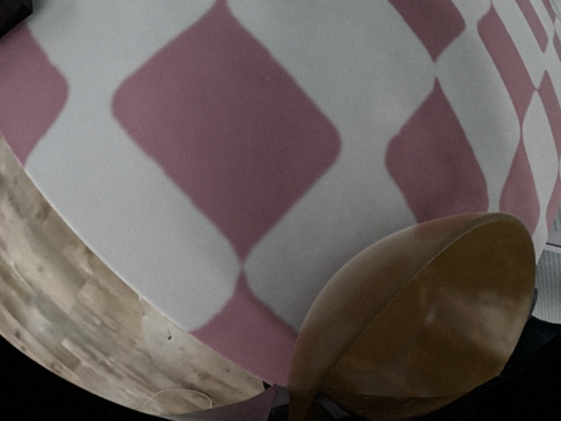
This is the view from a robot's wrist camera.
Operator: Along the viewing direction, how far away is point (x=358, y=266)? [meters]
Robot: Approximately 0.072 m.
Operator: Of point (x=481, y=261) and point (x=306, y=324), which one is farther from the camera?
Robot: I think point (x=481, y=261).
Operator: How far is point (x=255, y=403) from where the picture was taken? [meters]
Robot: I'd estimate 0.044 m.
